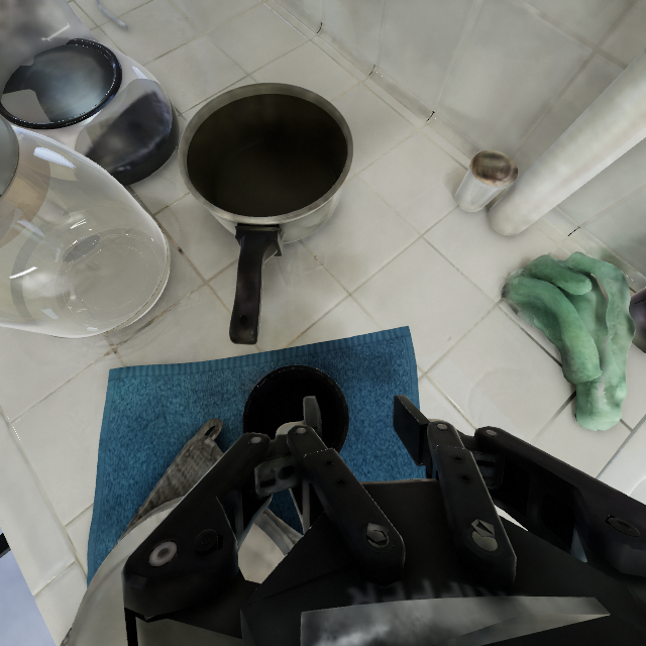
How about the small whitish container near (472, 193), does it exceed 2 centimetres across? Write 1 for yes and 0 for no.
1
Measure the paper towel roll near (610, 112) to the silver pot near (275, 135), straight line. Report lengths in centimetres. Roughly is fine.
31 centimetres
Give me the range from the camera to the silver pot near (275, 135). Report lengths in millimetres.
Roughly 329 millimetres.
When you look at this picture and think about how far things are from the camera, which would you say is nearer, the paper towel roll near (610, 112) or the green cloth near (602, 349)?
The paper towel roll is nearer.
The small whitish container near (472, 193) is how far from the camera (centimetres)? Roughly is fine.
Looks like 29 centimetres.
